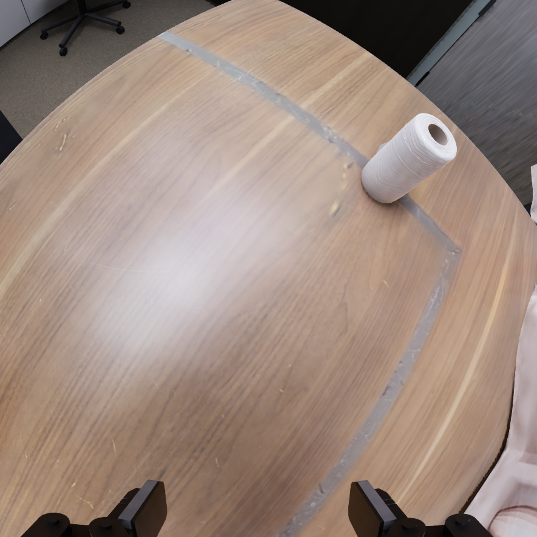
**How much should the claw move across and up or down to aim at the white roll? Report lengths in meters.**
0.127 to the right, then 0.218 up

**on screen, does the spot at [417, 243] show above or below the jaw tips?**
above

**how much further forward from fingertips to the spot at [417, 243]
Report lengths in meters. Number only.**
0.154

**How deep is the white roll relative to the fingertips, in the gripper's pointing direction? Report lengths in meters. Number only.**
0.059

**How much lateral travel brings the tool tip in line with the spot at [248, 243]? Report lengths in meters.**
0.008 to the left

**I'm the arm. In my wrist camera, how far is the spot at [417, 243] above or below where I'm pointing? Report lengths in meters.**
0.168 up

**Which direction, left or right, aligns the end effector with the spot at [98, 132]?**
left

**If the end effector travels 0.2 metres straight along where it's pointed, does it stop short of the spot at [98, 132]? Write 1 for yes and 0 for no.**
0

